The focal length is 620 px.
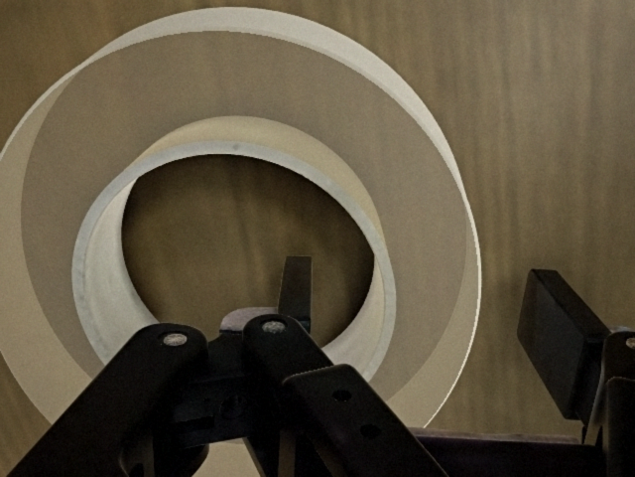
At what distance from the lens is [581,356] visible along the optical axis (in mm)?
131

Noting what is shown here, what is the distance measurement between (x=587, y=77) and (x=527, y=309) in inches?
2.46

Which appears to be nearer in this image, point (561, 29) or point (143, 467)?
point (143, 467)

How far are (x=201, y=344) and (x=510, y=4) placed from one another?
112mm

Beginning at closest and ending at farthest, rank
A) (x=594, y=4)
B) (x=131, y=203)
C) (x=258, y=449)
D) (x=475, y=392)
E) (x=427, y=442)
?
(x=427, y=442), (x=258, y=449), (x=594, y=4), (x=131, y=203), (x=475, y=392)

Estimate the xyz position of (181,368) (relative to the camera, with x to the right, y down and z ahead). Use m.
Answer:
(-0.024, 0.022, 0.107)

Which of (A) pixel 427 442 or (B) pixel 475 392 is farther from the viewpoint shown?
(B) pixel 475 392

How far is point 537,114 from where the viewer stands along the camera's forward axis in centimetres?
16.4

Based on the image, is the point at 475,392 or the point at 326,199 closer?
the point at 326,199

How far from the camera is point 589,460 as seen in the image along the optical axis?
0.093m

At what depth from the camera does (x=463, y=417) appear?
0.201 meters

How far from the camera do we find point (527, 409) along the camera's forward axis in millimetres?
200

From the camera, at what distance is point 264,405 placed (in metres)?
0.119

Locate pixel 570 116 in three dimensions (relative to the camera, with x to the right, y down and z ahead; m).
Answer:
(0.067, -0.032, 0.164)

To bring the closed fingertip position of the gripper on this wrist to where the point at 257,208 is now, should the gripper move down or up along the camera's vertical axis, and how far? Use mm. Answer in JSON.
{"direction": "up", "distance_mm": 22}

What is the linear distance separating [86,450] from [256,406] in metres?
0.039

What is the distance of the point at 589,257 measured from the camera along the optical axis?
0.589 ft

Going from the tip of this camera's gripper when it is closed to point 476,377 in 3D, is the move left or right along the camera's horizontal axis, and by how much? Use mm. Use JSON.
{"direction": "right", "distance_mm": 24}

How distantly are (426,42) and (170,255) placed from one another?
93 millimetres

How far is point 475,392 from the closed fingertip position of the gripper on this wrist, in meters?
0.050

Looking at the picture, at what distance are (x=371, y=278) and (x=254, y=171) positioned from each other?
0.153 feet

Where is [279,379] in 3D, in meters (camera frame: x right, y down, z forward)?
(-0.006, 0.024, 0.104)

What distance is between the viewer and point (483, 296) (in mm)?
184

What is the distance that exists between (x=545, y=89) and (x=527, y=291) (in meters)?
0.053

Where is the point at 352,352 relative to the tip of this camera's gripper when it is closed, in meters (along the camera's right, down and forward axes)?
(-0.017, 0.018, 0.002)

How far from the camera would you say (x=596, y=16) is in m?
0.155

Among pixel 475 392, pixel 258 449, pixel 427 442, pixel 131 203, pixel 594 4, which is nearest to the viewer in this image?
pixel 427 442
